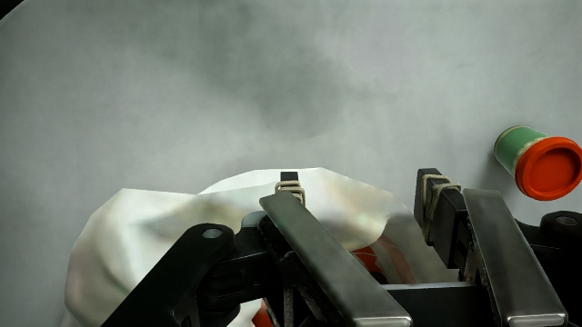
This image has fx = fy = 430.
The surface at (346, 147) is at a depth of 36.2 centimetres.
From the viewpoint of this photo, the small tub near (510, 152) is 34.1 centimetres away.
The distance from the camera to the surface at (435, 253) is 30.4 centimetres.
